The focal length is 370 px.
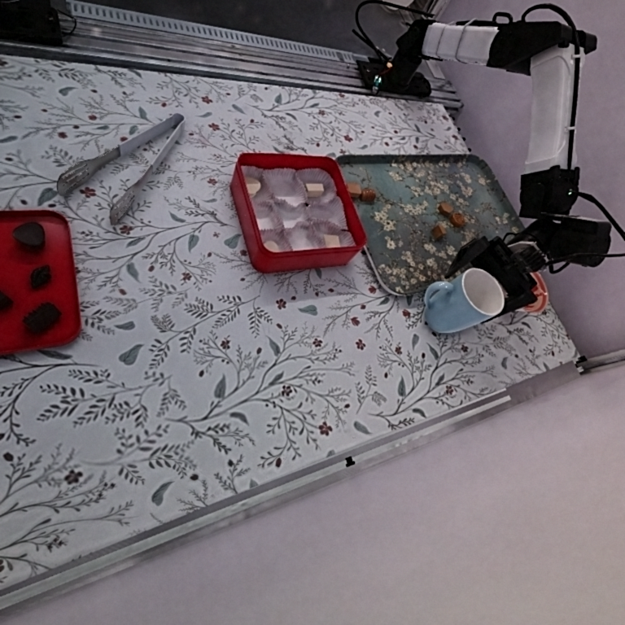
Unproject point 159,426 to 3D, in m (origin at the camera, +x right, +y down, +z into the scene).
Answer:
(-0.184, 0.136, 0.447)

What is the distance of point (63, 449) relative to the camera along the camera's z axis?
1.328ft

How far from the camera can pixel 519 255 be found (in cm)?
53.1

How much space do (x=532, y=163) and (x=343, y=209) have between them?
314mm

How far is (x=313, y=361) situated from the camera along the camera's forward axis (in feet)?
1.82

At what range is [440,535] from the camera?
217 mm

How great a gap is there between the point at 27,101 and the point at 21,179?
14.3 cm

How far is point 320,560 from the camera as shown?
0.786 ft

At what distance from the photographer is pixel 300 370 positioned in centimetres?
54.1

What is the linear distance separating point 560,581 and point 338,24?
1.15 metres

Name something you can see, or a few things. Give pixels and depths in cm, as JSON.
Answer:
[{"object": "dark ridged chocolate", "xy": [39, 314], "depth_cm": 42.4}, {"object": "blue mug", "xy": [446, 306], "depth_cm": 60.0}, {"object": "dark rounded triangular chocolate", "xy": [29, 239], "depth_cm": 45.6}, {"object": "red square box", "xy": [264, 259], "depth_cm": 54.4}]

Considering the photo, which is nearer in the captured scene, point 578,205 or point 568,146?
point 568,146

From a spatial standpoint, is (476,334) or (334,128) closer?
(476,334)

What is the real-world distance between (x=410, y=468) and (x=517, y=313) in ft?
1.56

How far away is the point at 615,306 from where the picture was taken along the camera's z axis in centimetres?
76.8

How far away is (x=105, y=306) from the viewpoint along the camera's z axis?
0.48m

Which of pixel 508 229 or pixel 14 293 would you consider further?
pixel 508 229

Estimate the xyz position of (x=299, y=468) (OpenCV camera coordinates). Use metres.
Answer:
(-0.018, 0.204, 0.487)
